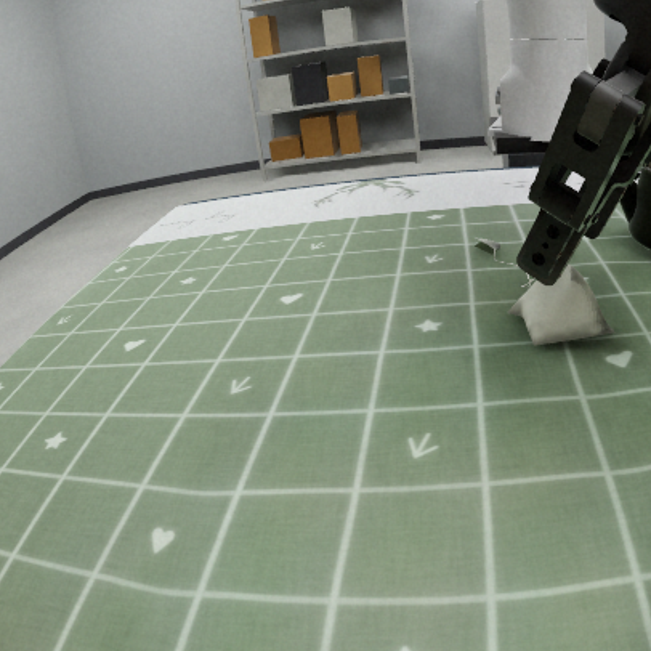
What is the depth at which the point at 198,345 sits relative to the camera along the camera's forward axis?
1.089 feet

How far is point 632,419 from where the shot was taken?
201 millimetres

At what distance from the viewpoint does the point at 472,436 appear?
21.7 cm

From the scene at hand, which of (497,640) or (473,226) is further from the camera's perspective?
(473,226)

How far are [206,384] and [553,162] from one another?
0.690 feet

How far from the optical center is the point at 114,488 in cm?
22.8

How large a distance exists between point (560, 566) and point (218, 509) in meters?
0.133

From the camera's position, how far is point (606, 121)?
0.487ft

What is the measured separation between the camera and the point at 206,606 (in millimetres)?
167

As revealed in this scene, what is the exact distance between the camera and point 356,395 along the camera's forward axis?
259 millimetres

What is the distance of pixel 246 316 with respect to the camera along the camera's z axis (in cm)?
35.5

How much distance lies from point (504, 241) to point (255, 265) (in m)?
0.200

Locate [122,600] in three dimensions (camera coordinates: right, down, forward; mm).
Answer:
(-79, 101, 173)

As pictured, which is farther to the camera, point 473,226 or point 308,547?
point 473,226

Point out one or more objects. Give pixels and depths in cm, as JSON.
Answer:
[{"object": "teabag", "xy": [558, 300], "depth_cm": 25.4}]

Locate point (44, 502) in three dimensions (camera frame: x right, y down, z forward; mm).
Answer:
(-138, 84, 225)

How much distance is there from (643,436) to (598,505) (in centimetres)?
4.5

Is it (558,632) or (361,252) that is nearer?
(558,632)
